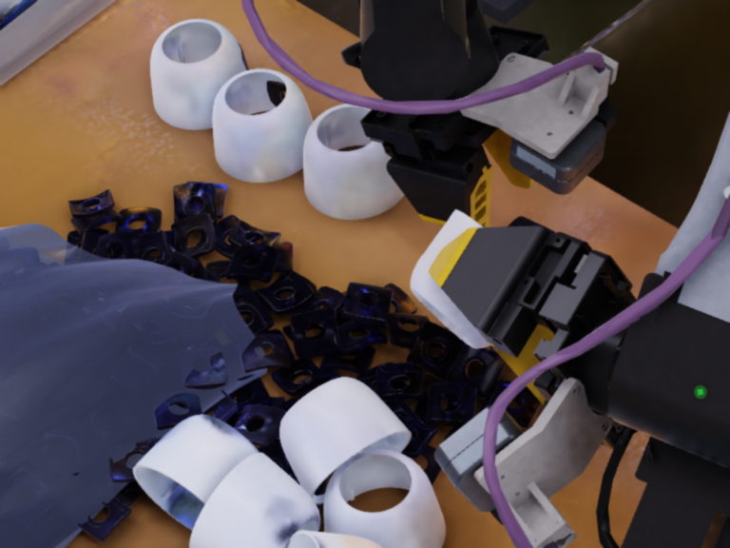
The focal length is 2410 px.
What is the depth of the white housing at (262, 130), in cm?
154.3
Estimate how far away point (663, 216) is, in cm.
188.2
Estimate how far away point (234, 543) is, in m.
1.282
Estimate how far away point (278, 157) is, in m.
1.520
